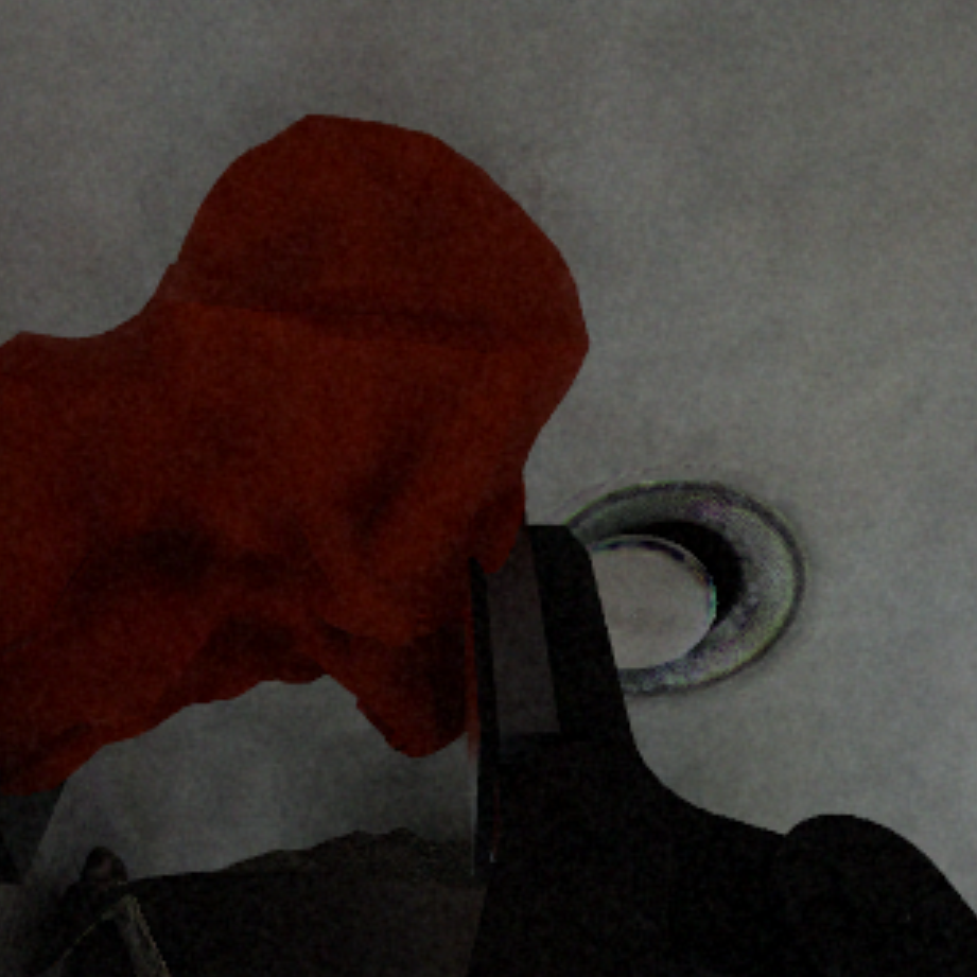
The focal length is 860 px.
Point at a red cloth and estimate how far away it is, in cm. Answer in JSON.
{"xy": [278, 536], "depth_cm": 8.6}
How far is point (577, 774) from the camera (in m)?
0.065
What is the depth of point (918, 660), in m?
0.206
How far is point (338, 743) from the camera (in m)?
0.232
